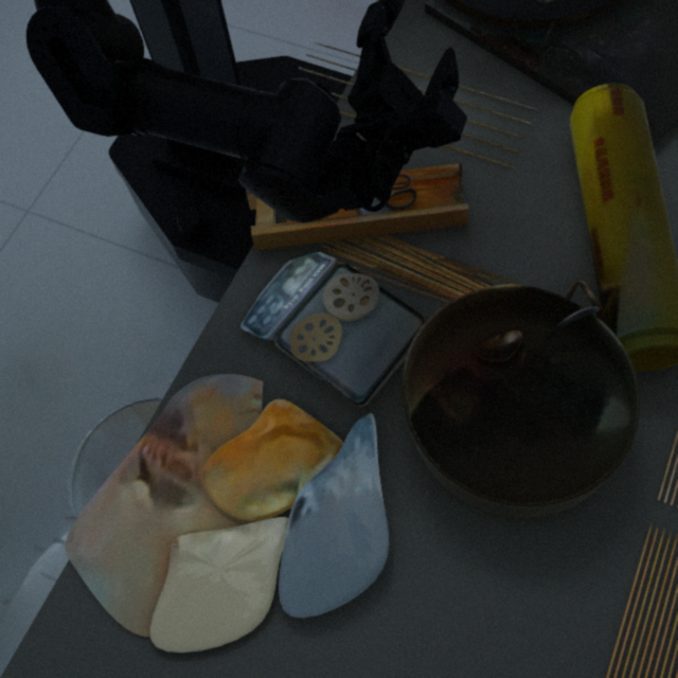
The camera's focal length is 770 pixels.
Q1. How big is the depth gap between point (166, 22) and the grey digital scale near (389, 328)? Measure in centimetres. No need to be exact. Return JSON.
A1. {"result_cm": 33}

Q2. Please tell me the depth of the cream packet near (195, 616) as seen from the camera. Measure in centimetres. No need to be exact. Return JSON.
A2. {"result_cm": 93}

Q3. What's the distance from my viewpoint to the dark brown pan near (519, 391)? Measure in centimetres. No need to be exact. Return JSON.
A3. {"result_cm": 99}

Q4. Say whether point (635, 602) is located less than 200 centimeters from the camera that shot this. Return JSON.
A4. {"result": true}

